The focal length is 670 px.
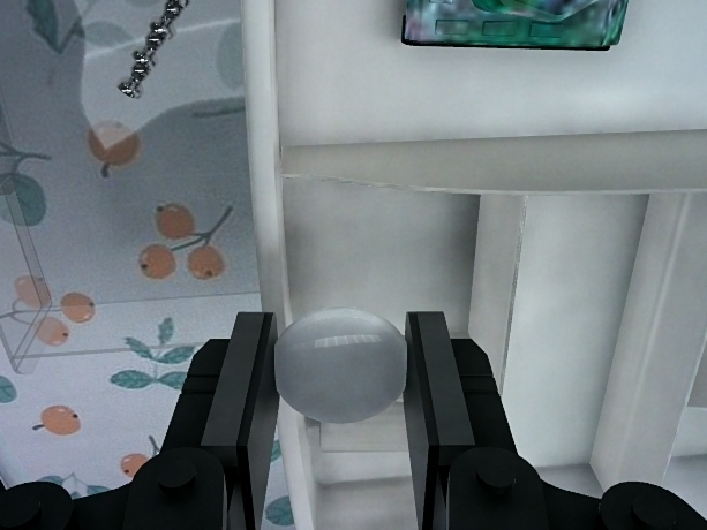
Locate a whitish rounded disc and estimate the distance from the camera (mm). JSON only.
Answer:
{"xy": [360, 353], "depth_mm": 123}

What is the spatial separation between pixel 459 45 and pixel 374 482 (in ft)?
0.466

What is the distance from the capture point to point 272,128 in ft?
0.463

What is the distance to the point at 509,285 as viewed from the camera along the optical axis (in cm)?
15.4

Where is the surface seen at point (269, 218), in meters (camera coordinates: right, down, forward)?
(-0.019, -0.010, 0.151)

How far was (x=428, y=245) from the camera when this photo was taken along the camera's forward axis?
0.182 metres

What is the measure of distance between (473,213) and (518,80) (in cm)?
3.6

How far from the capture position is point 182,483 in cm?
8.6

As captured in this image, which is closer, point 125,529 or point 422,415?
point 125,529

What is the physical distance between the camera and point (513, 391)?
0.692ft

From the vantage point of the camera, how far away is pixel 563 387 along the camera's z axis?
212 mm

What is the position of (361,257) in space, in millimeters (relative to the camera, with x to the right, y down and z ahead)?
(2, -2, 182)

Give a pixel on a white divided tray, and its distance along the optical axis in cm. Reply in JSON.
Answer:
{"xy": [670, 354], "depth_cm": 17.4}

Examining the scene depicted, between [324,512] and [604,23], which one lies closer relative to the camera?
[604,23]

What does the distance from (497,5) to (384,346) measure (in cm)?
6.9

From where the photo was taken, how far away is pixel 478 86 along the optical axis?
16.2cm

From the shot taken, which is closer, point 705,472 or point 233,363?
point 233,363

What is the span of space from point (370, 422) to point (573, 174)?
0.088 meters

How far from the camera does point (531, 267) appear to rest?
189mm
